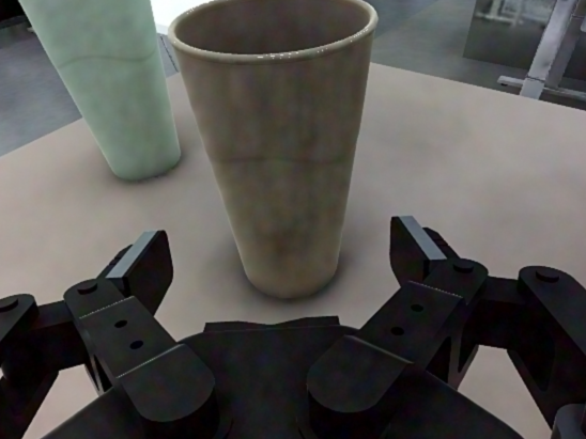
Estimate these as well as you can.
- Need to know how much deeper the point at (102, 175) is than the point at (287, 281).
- 122mm
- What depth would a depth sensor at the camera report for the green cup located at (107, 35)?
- 256mm
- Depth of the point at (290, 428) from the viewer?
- 63mm
